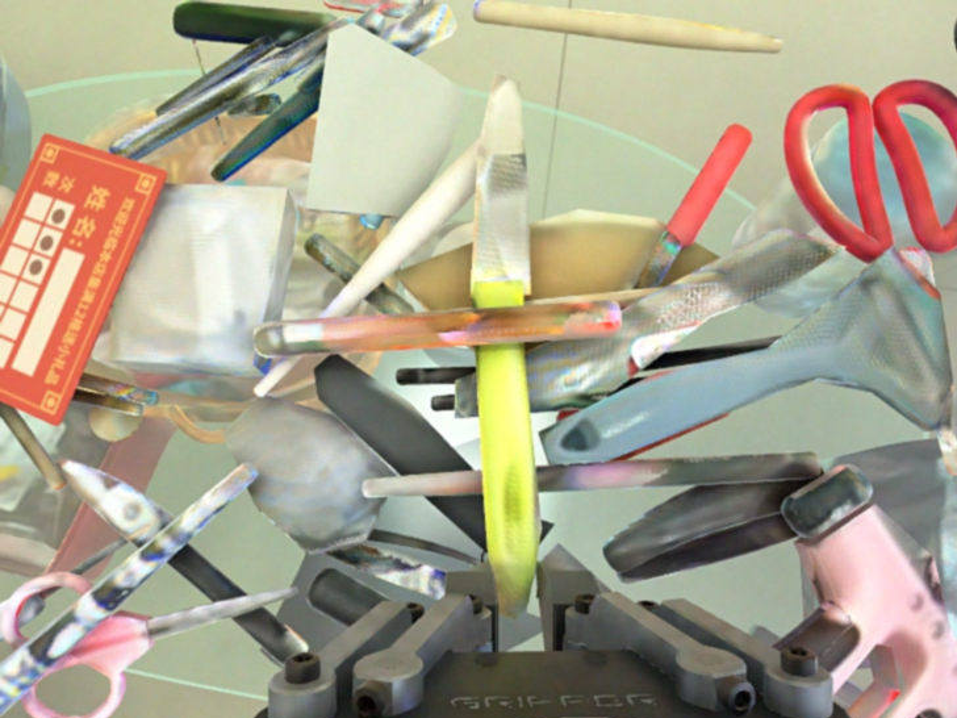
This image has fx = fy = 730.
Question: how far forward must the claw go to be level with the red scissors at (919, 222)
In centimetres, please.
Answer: 4.3 cm

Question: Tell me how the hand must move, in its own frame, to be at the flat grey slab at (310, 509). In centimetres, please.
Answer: left 6.5 cm, up 1.7 cm, forward 1.6 cm

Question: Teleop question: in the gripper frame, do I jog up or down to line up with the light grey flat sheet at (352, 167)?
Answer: up

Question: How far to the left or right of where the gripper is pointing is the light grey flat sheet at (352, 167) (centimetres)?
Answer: left 5.5 cm

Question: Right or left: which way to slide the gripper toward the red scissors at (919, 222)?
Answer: right

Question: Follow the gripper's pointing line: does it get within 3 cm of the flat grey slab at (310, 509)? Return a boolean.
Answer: false

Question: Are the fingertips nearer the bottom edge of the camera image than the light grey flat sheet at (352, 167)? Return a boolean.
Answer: true

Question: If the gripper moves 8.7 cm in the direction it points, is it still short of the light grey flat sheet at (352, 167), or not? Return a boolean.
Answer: false

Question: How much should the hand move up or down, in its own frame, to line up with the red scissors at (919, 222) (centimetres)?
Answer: up 11.7 cm

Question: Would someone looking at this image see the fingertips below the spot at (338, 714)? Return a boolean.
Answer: false

